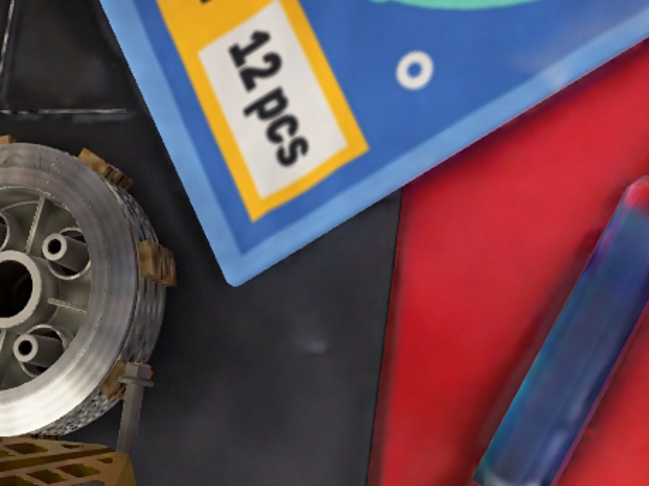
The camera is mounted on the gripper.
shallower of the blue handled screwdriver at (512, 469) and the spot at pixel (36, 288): blue handled screwdriver at (512, 469)
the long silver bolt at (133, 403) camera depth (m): 0.29
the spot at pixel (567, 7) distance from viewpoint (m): 0.33
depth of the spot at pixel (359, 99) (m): 0.34
